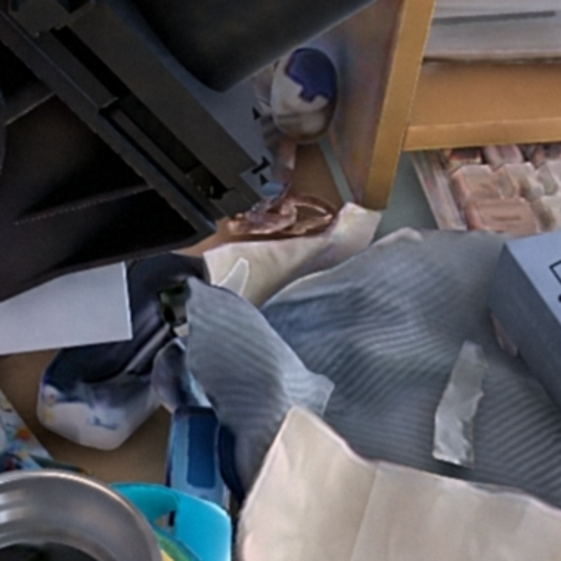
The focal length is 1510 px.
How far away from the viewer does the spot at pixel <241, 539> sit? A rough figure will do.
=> 47 centimetres
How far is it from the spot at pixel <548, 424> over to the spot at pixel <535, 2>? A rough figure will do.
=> 20 centimetres
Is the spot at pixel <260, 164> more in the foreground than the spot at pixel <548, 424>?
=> yes
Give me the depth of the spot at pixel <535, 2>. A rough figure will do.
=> 64 centimetres
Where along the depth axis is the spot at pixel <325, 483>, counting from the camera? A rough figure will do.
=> 49 centimetres
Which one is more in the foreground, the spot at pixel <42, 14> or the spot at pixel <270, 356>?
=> the spot at pixel <42, 14>
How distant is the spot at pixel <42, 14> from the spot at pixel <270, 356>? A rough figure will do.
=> 19 centimetres
